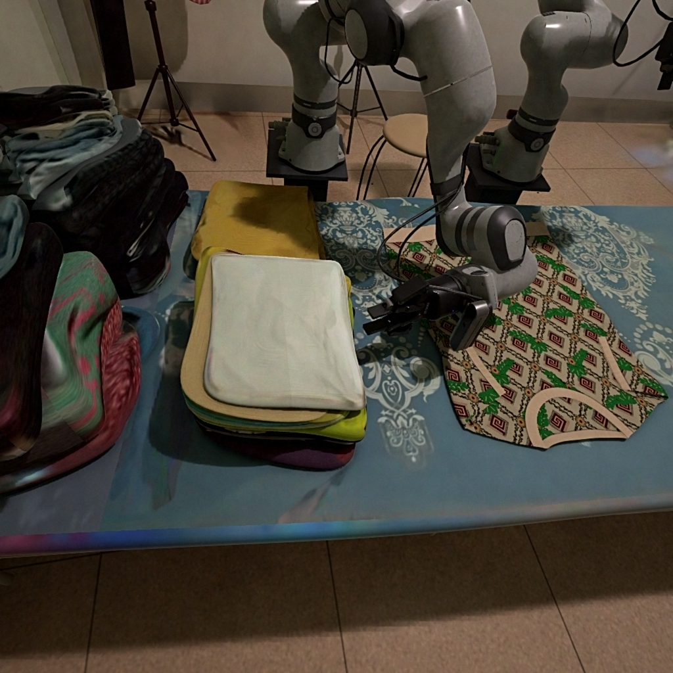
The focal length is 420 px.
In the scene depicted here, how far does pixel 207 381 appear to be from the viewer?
600 millimetres

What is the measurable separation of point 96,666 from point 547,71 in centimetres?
163.1

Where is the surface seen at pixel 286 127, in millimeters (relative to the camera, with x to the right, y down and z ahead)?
(-137, -572, 1144)

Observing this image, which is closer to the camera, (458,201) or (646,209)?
(458,201)

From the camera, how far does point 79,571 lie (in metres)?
0.92

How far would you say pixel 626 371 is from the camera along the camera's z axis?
846 millimetres

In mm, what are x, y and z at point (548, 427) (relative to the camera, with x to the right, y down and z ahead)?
(381, 164, 752)

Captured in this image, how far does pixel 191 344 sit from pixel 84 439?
0.640ft

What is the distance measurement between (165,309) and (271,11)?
2.139 ft

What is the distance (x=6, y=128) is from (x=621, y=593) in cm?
155.4

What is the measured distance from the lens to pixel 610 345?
0.89 m

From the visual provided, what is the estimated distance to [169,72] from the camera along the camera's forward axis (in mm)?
1715

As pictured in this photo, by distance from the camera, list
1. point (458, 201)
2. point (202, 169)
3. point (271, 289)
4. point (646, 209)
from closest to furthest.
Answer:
point (271, 289) < point (458, 201) < point (646, 209) < point (202, 169)

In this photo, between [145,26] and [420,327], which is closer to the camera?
[420,327]

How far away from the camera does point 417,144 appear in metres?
1.25

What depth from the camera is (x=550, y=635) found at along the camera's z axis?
0.94 m

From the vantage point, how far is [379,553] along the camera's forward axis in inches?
39.51
